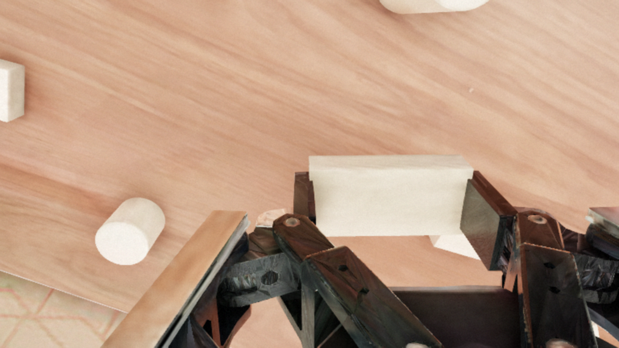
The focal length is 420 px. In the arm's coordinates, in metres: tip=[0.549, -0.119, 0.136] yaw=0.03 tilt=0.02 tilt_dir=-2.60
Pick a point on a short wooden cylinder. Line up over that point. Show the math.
Short wooden cylinder: at (125, 237)
Spot straight below the gripper: (363, 132)
Error right in the image ~ -0.132 m
Error up in the image ~ -0.050 m
Image right, in the arm's axes = (cos(yaw), sin(yaw)) = (cos(0.03), sin(0.03)) = (1.000, 0.030)
Image up, in the arm's axes = (-sin(yaw), cos(yaw)) = (-0.030, 1.000)
Move = error right * image right + error up * image up = -0.132 * (1.000, 0.030) + (-0.050) * (-0.030, 1.000) = (-0.131, -0.054) m
Goal = tip + move = (0.549, -0.119) + (-0.131, -0.054) = (0.418, -0.173) m
Length of the move = sqrt((-0.131)**2 + (-0.054)**2) = 0.142 m
Lined up already (within 0.02 m)? 0.142 >= 0.02, so no
